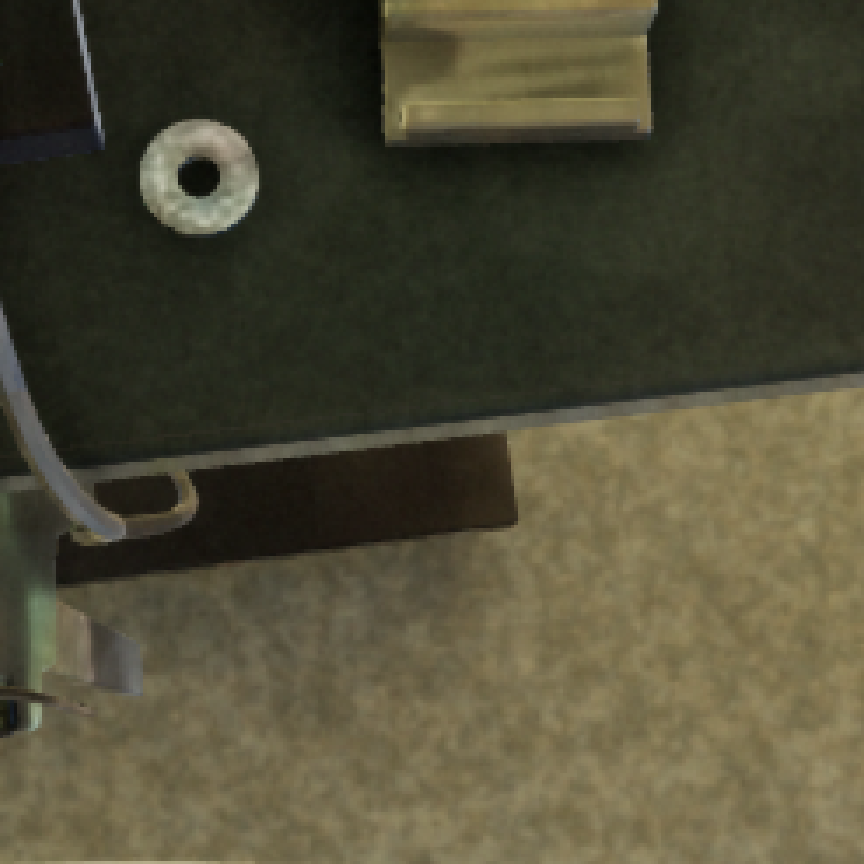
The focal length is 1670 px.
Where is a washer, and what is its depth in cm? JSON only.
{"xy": [239, 204], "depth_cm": 26.6}
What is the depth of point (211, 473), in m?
0.971
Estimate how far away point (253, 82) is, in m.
0.271
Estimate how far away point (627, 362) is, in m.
0.268
